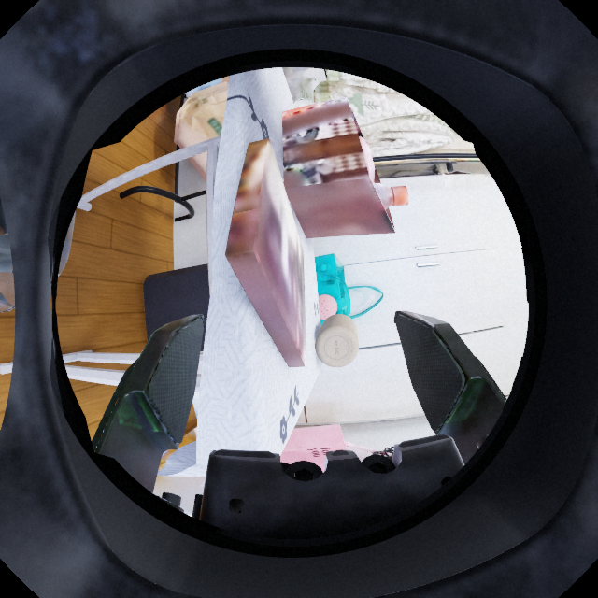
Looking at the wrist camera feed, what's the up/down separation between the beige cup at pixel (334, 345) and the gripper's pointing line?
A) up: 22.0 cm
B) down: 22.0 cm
B
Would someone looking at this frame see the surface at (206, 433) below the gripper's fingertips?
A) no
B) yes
B
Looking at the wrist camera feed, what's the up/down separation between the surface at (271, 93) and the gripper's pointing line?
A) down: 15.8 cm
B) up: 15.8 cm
B
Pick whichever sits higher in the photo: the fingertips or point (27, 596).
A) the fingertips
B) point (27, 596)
A
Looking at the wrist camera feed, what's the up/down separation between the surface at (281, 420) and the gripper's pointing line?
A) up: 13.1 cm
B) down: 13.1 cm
B
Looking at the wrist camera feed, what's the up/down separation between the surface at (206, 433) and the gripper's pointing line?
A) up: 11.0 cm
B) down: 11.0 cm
B
